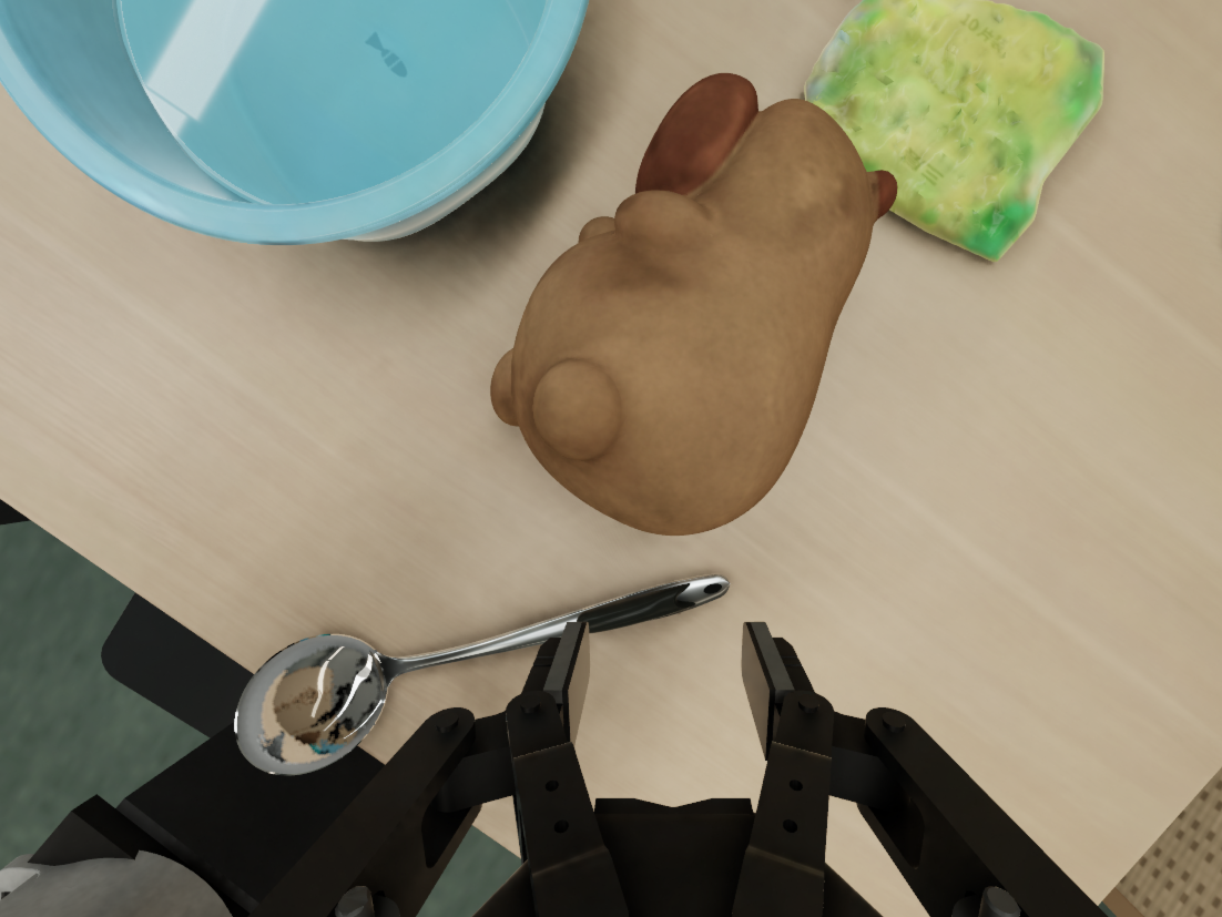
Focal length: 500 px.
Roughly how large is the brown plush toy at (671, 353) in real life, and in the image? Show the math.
True span: about 18.6 cm
Endpoints: (594, 508), (800, 98)
Span in pixels = sqrt((800 - 594)^2 + (508 - 98)^2) = 459 px
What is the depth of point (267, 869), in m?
0.350
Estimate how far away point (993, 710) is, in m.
0.320
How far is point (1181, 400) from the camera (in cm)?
30.4
